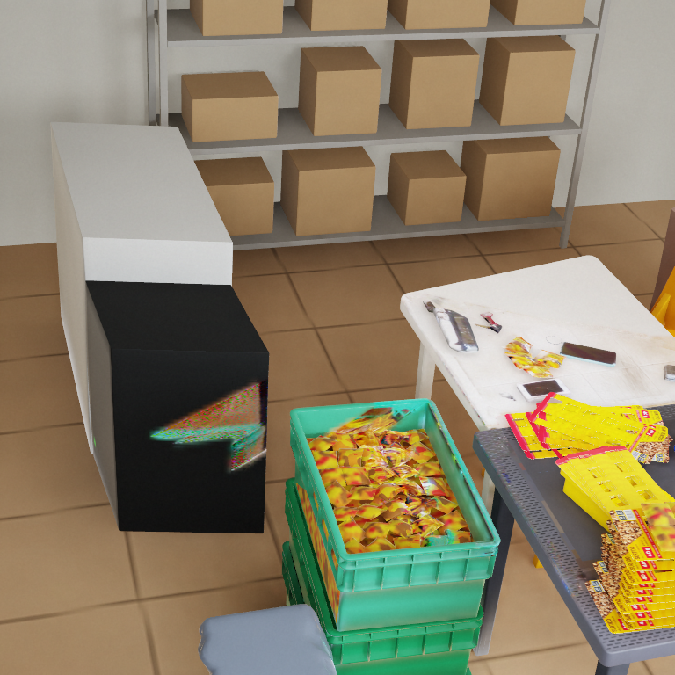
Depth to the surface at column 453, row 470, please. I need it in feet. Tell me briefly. The surface at column 453, row 470 sits about 10.6 feet away.
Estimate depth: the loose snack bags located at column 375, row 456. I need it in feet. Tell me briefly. Its depth is about 10.8 feet.
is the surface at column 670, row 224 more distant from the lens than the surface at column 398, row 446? yes
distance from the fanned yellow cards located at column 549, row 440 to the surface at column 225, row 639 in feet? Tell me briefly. Roughly 3.2 feet.
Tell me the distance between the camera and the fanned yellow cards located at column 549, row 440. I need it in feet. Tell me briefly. 10.7 feet or so.
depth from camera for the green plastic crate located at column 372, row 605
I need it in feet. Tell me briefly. I'd say 9.8 feet.
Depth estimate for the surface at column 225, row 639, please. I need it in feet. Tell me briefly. Depth: 9.6 feet.
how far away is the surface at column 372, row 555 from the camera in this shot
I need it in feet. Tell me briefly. 9.5 feet or so.
